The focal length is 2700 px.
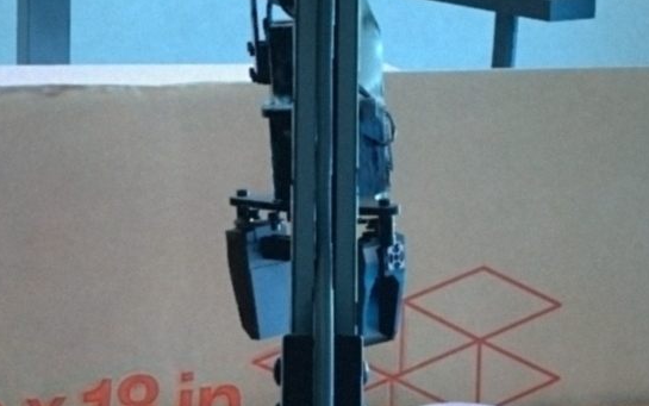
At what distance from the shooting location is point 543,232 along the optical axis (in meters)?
1.351

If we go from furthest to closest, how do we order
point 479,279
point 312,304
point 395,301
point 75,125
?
1. point 479,279
2. point 75,125
3. point 395,301
4. point 312,304

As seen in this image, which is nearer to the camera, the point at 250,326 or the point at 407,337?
the point at 250,326

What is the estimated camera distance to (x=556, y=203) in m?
1.350

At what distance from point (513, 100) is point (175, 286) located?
7.53 inches

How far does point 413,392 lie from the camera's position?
1.346m

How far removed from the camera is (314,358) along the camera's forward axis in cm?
81.6

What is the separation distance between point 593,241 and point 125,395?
0.250 metres

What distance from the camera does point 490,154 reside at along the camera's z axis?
4.374 ft

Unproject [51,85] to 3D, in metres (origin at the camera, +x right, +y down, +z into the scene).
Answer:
(-0.127, -0.055, 1.256)

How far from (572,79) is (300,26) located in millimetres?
510

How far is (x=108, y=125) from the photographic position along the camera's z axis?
1.269 metres

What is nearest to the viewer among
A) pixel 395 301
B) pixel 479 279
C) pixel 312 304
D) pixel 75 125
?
pixel 312 304

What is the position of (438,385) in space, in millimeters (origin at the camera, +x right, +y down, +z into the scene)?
(57, 91, 1350)

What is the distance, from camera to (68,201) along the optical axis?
1270mm

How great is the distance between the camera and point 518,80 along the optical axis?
133.0 centimetres

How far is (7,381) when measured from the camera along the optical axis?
1.278m

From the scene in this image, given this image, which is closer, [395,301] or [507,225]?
[395,301]

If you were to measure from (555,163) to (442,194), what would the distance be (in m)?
0.061

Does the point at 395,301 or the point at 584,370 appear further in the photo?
the point at 584,370

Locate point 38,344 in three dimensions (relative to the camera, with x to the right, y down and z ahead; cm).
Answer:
(-13.5, 6.7, 127.9)

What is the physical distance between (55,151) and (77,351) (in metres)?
0.098

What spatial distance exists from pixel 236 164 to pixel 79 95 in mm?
85
